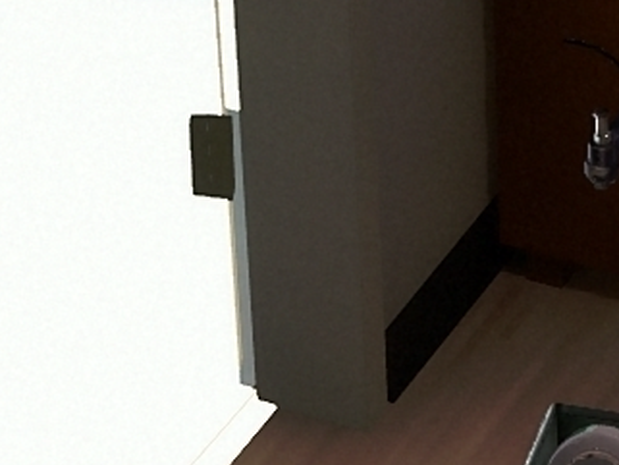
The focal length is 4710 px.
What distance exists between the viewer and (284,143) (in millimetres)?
5490

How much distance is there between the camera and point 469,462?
5632 millimetres

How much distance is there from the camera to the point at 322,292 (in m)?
5.59

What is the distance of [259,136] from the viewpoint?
550.2 centimetres

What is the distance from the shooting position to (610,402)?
18.750 ft

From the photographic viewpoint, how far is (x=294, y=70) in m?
5.42

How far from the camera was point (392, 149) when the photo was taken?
557.0 cm
